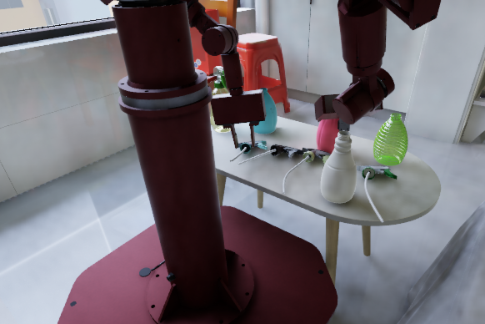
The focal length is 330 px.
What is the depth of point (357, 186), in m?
0.81
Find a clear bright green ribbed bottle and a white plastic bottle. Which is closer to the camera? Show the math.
Clear bright green ribbed bottle: pixel (386, 141), depth ≈ 85.3 cm
White plastic bottle: pixel (344, 179), depth ≈ 71.4 cm
Comparison: 71.4 < 85.3
Answer: white plastic bottle
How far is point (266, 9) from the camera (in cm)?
226.8
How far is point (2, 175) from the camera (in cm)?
148.1
